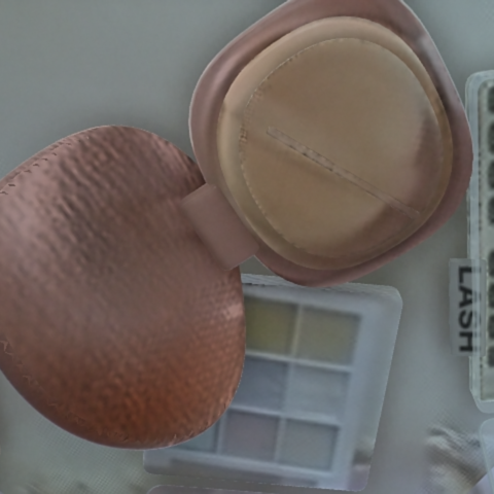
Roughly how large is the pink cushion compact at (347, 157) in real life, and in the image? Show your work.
Real size ≈ 5.0 cm
Edges: (288, 59), (394, 236)
Size in the image = √((394 − 288)² + (236 − 59)²) = 206 px
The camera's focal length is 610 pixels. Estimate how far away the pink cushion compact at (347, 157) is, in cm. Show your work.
Depth = focal length × real size ÷ size in the image = 610 × 5.0 ÷ 206 = 14.8 cm
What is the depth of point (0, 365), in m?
0.120
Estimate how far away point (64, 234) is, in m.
0.136
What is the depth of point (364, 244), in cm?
15.4
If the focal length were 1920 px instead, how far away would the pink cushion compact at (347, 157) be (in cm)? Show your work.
Depth = focal length × real size ÷ size in the image = 1920 × 5.0 ÷ 206 = 46.6 cm
